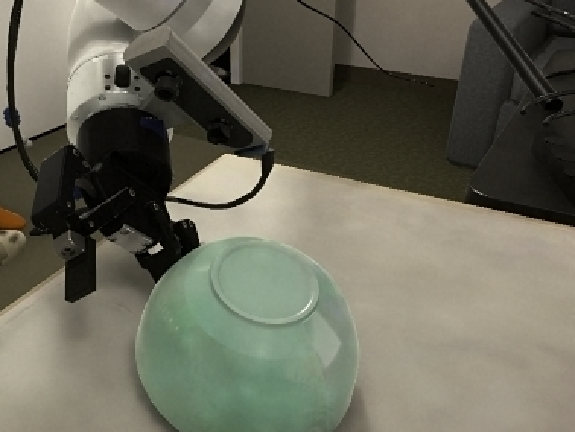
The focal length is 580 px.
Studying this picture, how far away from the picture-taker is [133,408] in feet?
1.198

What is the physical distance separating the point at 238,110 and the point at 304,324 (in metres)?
0.191

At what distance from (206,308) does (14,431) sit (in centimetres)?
15.3

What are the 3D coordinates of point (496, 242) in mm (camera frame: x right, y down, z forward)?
(189, 25, 563)

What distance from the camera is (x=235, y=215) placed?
59.3 cm

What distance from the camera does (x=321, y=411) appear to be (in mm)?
332

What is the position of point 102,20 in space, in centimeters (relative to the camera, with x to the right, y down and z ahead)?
(-15.8, -16.7, 48.3)

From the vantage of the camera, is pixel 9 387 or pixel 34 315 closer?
pixel 9 387

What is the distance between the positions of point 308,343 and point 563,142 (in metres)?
0.546

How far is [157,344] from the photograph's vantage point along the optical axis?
33.3cm

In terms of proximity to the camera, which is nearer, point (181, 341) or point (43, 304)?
point (181, 341)

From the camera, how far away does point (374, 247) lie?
549 mm

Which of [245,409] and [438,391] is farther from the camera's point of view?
[438,391]

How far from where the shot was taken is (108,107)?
0.441m

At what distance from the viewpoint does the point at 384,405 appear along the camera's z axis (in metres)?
0.382

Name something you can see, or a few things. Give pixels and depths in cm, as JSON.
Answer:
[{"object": "mint green bowl", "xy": [277, 332], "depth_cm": 31.8}]

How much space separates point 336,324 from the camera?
1.125 ft

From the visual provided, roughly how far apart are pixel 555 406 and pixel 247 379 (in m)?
0.209
